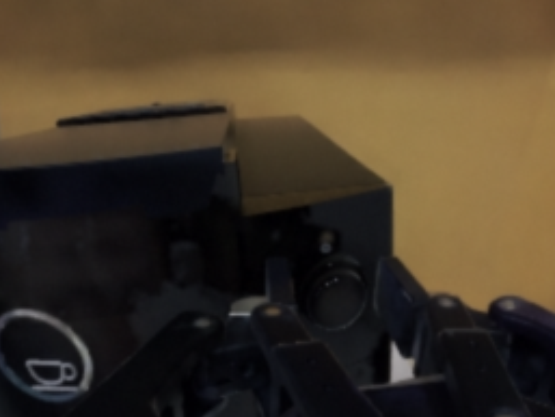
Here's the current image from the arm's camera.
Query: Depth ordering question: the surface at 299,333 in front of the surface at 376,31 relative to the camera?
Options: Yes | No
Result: Yes
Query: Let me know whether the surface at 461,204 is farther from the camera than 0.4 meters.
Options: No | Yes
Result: Yes
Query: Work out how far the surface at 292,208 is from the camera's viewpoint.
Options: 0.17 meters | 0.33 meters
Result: 0.17 meters
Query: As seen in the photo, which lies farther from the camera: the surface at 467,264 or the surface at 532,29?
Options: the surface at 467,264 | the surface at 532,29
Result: the surface at 467,264
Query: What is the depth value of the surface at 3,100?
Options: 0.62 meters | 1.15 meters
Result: 0.62 meters
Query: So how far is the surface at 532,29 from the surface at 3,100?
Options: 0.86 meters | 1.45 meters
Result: 0.86 meters
